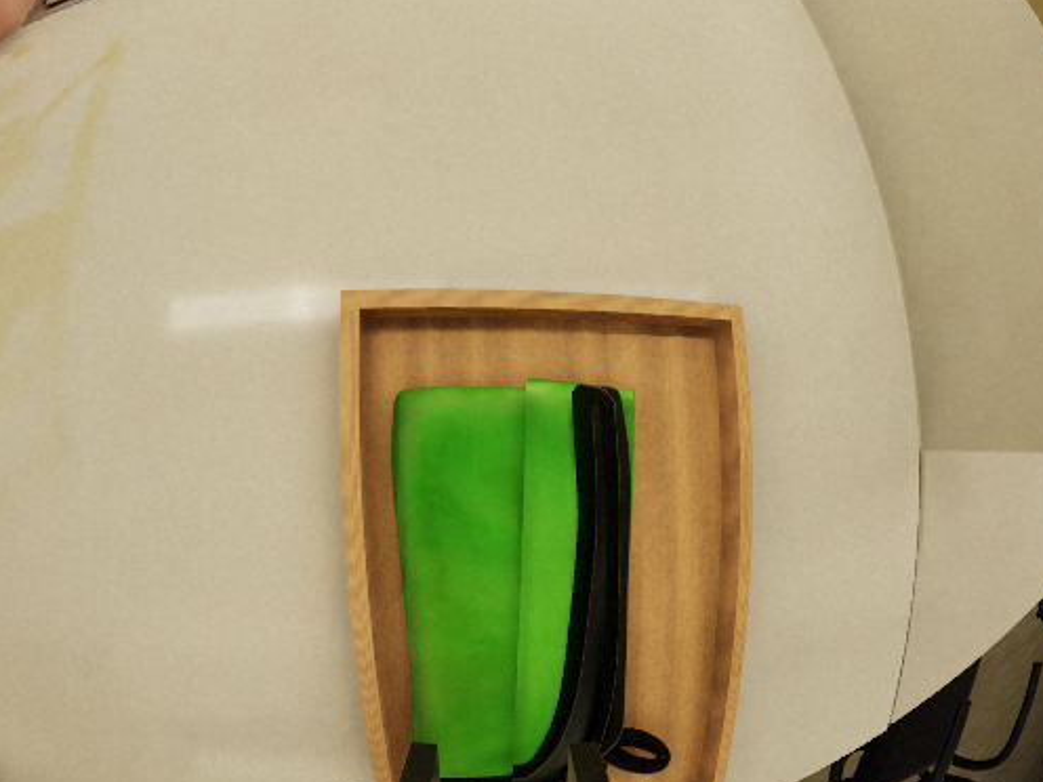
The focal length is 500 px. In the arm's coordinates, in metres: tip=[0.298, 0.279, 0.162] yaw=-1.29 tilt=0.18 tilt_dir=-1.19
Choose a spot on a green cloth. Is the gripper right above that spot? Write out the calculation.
Green cloth: pixel (526, 484)
Where the gripper would land: (464, 648)
Error right in the picture ≈ 0.026 m
Error up in the picture ≈ 0.074 m
Picture right, in the arm's axes = (cos(yaw), sin(yaw)) = (cos(-1.29), sin(-1.29)) = (0.277, -0.961)
Picture up, in the arm's axes = (-sin(yaw), cos(yaw)) = (0.961, 0.277)
Move = error right · picture right + error up · picture up = 0.026 · (0.277, -0.961) + 0.074 · (0.961, 0.277) = (0.078, -0.004) m
Target = tip + move = (0.298, 0.279) + (0.078, -0.004) = (0.376, 0.275) m
Length of the move = √(0.078² + (-0.004)²) = 0.078 m
Lined up (within 0.02 m)? 0.078 ≥ 0.02, so no
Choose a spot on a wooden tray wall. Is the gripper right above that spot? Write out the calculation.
Wooden tray wall: pixel (732, 577)
Where the gripper would land: (464, 648)
Error right in the picture ≈ 0.135 m
Error up in the picture ≈ 0.023 m
Picture right, in the arm's axes = (cos(yaw), sin(yaw)) = (cos(-1.29), sin(-1.29)) = (0.277, -0.961)
Picture up, in the arm's axes = (-sin(yaw), cos(yaw)) = (0.961, 0.277)
Move = error right · picture right + error up · picture up = 0.135 · (0.277, -0.961) + 0.023 · (0.961, 0.277) = (0.059, -0.123) m
Target = tip + move = (0.298, 0.279) + (0.059, -0.123) = (0.357, 0.156) m
Length of the move = √(0.059² + (-0.123)²) = 0.136 m
Lined up (within 0.02 m)? 0.136 ≥ 0.02, so no
